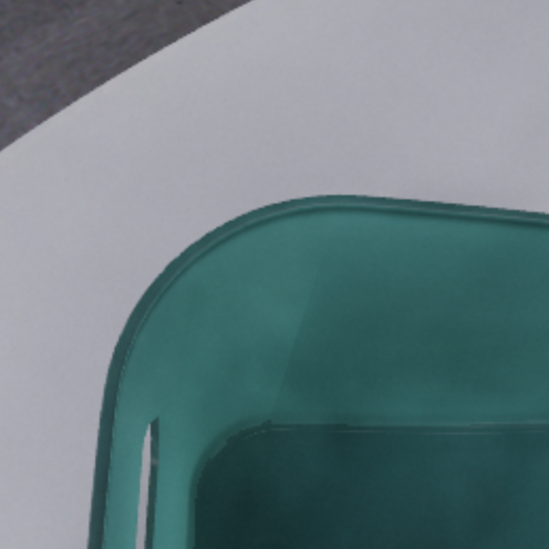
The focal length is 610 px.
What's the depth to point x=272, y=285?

Around 174 millimeters.

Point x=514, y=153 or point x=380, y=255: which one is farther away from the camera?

Point x=514, y=153.

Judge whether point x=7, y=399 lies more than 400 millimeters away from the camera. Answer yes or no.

No.

